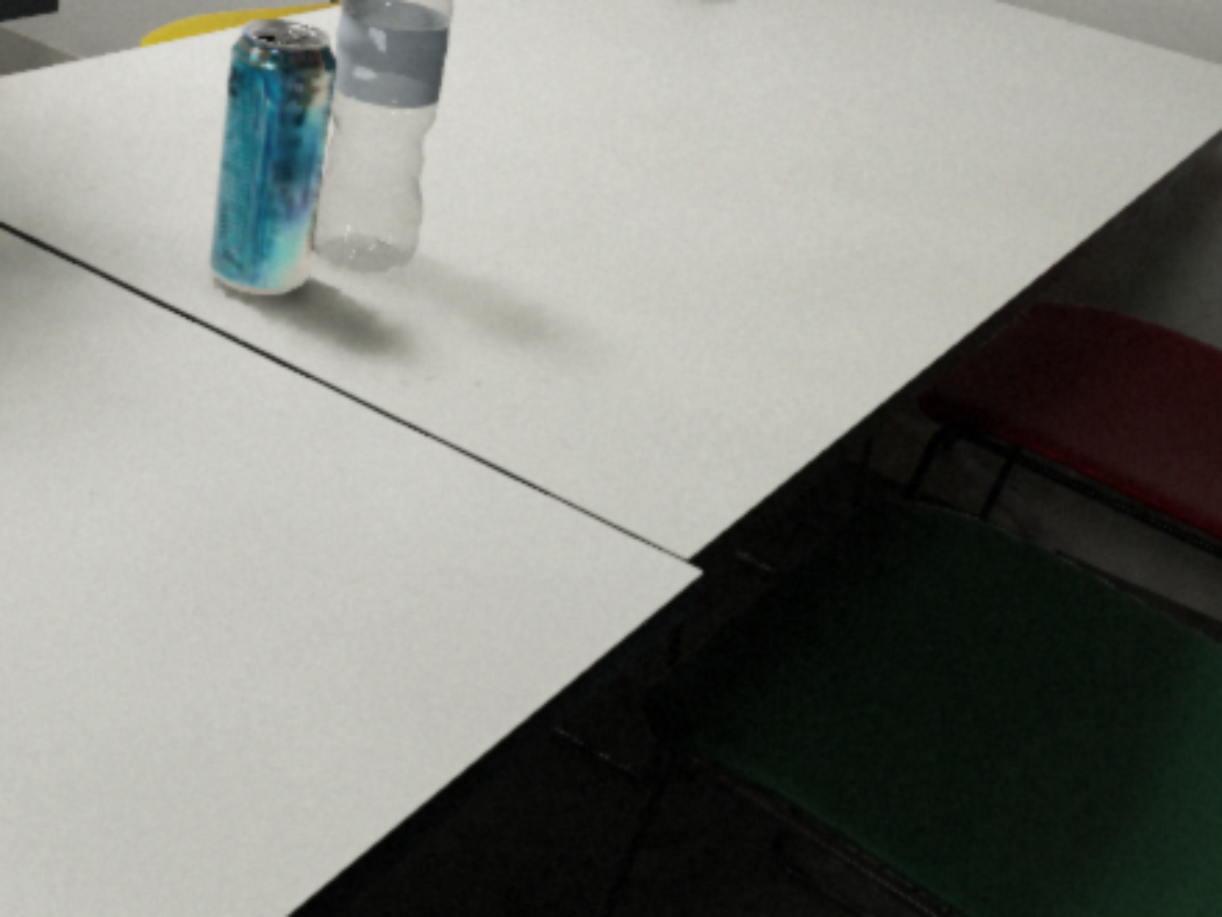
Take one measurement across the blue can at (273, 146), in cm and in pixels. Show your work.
Real span: about 17.3 cm
Opposite edges: (258, 293), (287, 19)
Span in pixels = sqrt((287 - 258)^2 + (293 - 19)^2) = 276 px
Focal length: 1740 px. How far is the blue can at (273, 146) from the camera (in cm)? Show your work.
Depth = focal length * real span / span in pixels = 1740 * 17.3 / 276 = 109.1 cm
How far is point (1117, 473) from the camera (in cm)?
171.1
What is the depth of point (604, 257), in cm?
125.7
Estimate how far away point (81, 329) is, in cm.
103.4
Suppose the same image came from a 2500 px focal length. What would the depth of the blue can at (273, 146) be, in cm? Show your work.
Depth = focal length * real span / span in pixels = 2500 * 17.3 / 276 = 156.7 cm
